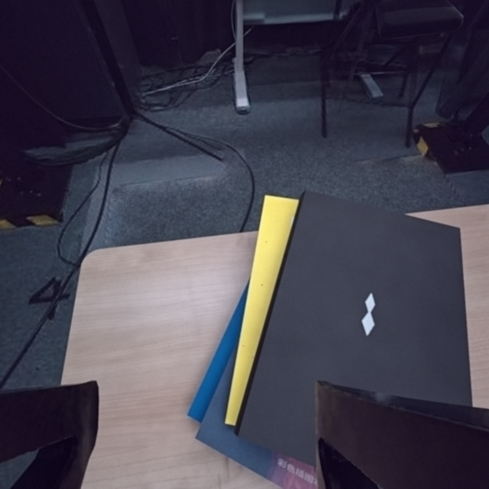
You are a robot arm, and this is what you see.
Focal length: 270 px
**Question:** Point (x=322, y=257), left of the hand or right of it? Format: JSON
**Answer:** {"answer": "right"}

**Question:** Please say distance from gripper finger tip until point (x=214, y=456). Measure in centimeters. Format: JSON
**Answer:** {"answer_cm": 24.0}

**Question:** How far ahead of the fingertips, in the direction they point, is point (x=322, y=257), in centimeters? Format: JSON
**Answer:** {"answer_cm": 17.0}

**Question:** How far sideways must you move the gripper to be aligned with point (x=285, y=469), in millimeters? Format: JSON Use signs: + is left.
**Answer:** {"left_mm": -40}

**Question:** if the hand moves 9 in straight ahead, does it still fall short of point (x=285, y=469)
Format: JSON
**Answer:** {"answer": false}

